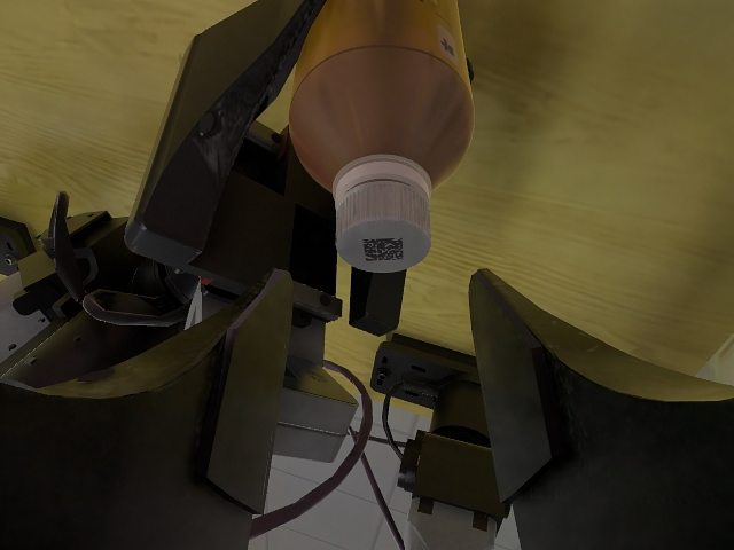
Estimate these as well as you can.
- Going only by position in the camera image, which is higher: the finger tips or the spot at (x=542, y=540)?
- the finger tips
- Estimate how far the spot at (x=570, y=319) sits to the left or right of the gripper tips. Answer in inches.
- right: 6.9 inches
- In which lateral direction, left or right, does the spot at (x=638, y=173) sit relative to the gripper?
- right
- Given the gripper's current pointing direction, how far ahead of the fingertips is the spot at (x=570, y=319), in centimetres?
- about 11.9 centimetres
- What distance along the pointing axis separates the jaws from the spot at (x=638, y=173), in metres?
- about 0.163 metres
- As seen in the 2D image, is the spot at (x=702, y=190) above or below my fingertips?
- above
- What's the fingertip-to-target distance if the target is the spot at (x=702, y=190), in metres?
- about 0.301 metres
